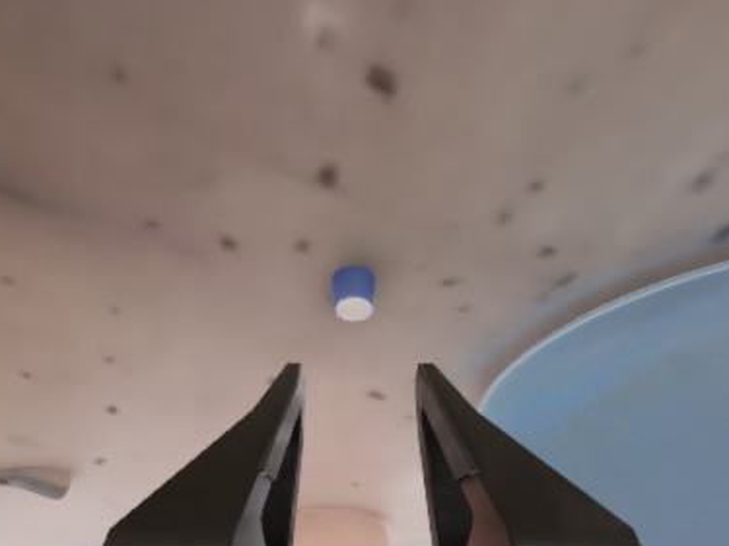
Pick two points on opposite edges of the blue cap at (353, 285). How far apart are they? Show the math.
True size ≈ 2.2 cm
Edge pixels: (353, 266), (353, 320)
Size in pixels = 320 - 266 = 54 px
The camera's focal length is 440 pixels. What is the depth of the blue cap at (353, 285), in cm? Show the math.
Distance = focal length * true size / size in pixels = 440 * 2.2 / 54 = 17.9 cm
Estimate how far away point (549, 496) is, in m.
0.079
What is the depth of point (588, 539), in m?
0.070
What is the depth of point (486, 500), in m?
0.080
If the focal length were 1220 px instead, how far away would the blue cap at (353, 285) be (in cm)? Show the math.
Distance = focal length * true size / size in pixels = 1220 * 2.2 / 54 = 49.7 cm
